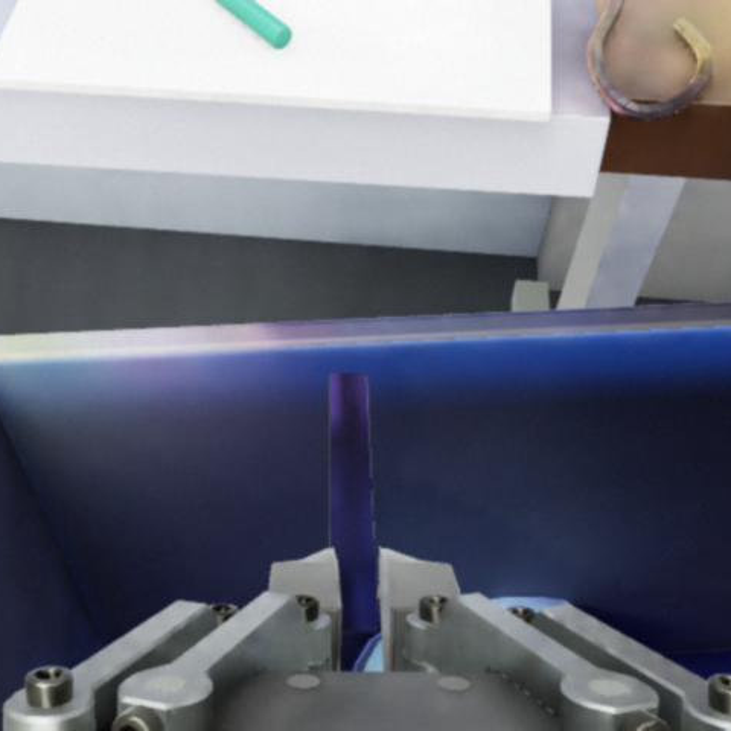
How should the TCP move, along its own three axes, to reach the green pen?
You'd move 3.3 cm left, 15.6 cm up and 15.5 cm forward.

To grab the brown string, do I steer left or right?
Pretty sure it's right.

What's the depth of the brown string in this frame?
It's about 35.7 cm away.

